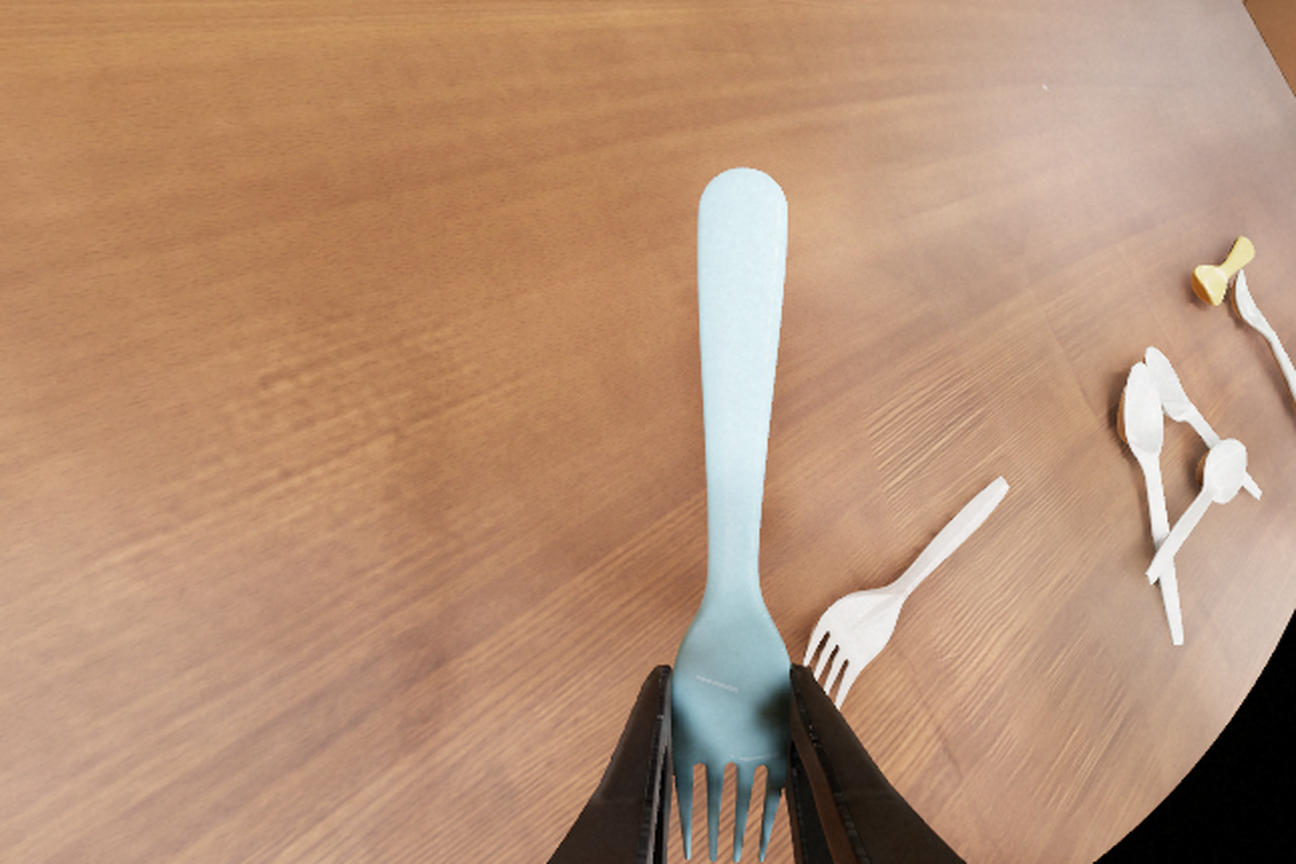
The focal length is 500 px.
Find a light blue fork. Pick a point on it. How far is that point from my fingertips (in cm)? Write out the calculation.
Where the fingertips would meet: pixel (731, 689), depth ≈ 10.8 cm
Light blue fork: pixel (742, 238), depth ≈ 11.6 cm
Ahead = object depth - fingertip depth = 11.6 - 10.8 = 0.8 cm
Right of the fingertips ≈ 0.3 cm
Down from the fingertips ≈ -10.1 cm
Total distance = √(ahead² + right² + down²) = √(0.8² + 0.3² + (-10.1)²) = 10.1 cm
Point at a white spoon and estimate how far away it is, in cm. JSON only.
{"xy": [1218, 487], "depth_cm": 31.6}
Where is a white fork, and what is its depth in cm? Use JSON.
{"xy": [871, 617], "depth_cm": 19.7}
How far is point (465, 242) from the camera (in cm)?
17.3
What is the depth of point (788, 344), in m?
0.221
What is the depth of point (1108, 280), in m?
0.347
